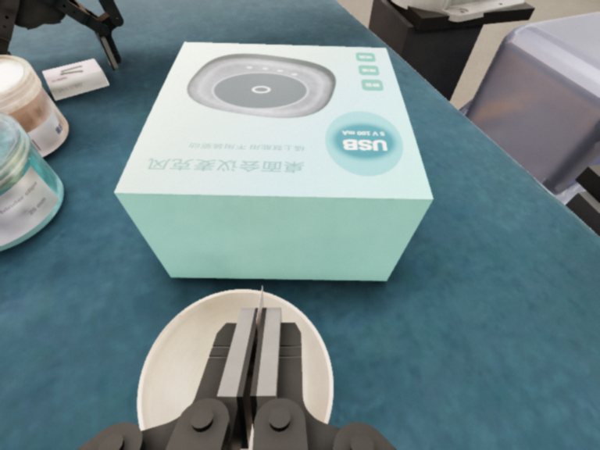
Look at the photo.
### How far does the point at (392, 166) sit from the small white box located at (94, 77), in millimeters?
about 381 mm

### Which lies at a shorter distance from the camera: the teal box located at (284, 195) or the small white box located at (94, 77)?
the teal box

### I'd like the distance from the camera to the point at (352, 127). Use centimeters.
about 19.6 cm

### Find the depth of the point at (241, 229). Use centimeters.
about 18.8 cm

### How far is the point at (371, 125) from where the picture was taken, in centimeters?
about 19.8 cm

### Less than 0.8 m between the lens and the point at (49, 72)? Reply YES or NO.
YES

